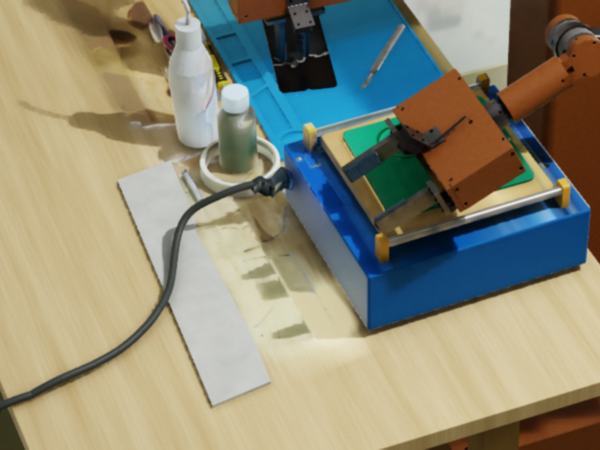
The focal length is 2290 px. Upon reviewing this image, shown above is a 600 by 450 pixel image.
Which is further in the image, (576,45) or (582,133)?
(582,133)

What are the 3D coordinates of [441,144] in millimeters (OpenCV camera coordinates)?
(158, -90, 2562)

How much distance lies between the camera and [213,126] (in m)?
2.909

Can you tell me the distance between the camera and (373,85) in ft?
9.873

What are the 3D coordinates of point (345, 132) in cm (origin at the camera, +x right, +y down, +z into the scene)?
(5.4, -11.1, 274.7)

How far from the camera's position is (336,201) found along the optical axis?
2698 millimetres

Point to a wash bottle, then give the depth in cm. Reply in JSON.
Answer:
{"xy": [202, 123], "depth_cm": 289.5}

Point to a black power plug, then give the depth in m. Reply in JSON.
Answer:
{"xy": [288, 183], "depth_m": 2.765}

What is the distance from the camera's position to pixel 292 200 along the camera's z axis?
281.0cm

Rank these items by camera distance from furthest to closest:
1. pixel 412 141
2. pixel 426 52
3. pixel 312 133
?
pixel 426 52
pixel 312 133
pixel 412 141

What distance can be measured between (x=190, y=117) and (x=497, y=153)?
51.4cm

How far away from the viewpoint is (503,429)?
105.02 inches

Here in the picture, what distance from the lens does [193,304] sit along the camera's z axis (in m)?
2.706

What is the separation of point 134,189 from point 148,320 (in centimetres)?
24.4

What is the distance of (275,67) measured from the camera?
3038 mm

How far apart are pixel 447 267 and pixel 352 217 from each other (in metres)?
0.129

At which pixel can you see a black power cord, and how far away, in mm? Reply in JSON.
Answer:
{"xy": [186, 218], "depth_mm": 2770}

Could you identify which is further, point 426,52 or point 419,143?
point 426,52

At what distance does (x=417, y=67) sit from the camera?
9.958ft

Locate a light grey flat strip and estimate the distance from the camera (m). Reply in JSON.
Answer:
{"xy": [203, 335], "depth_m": 2.666}

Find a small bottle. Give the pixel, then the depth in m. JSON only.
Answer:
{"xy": [232, 158], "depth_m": 2.869}

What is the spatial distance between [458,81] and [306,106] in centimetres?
40.9
